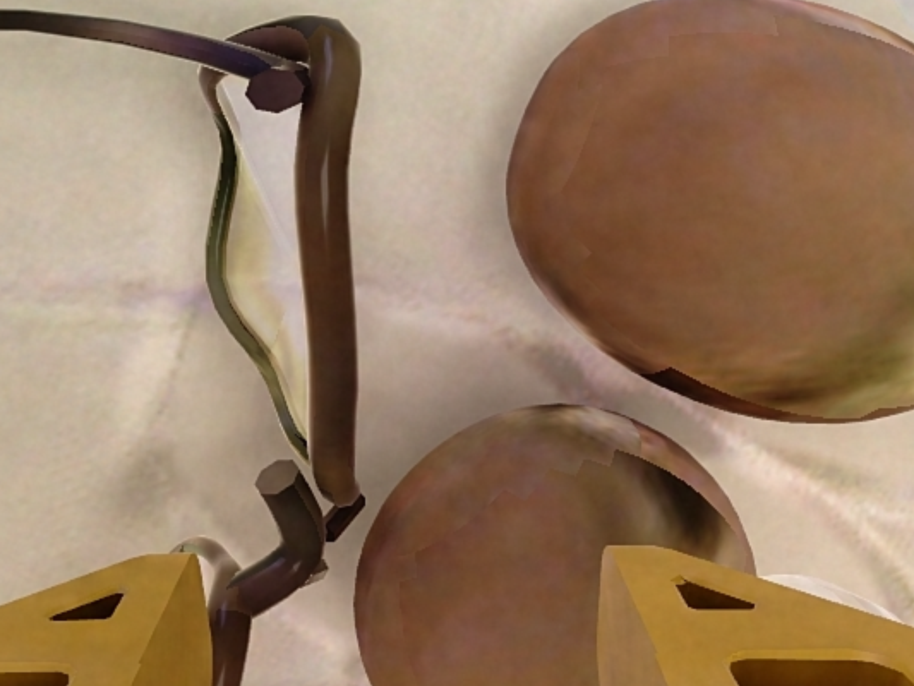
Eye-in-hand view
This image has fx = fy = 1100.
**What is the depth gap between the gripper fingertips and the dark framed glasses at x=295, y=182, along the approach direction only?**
about 50 millimetres

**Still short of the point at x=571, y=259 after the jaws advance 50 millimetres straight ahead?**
yes

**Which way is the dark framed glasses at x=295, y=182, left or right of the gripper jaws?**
left

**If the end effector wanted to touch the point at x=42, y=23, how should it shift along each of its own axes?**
left: 43 millimetres; up: 32 millimetres; forward: 56 millimetres

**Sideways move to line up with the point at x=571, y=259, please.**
right: 24 millimetres

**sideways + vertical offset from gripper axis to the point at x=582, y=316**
right: 26 millimetres; down: 12 millimetres

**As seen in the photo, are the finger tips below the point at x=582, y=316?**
yes

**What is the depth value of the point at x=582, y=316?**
about 156 millimetres

